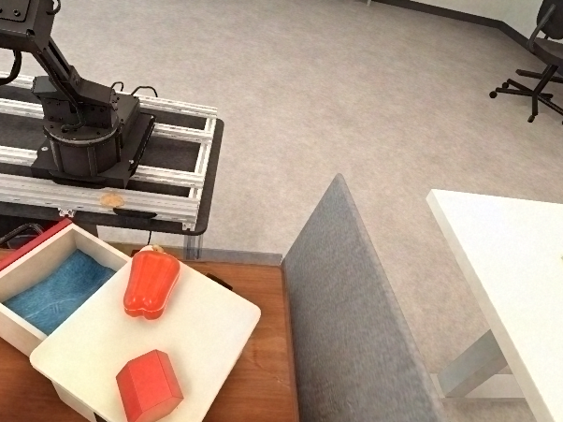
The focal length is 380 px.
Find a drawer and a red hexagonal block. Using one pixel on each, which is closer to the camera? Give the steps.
Drawer: at (44, 253), depth ≈ 41.4 cm
Red hexagonal block: at (160, 386), depth ≈ 28.3 cm
Compare the depths: 28.3 < 41.4
Closer to the camera: red hexagonal block
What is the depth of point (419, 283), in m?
1.474
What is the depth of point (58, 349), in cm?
32.2
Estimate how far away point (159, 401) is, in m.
0.276
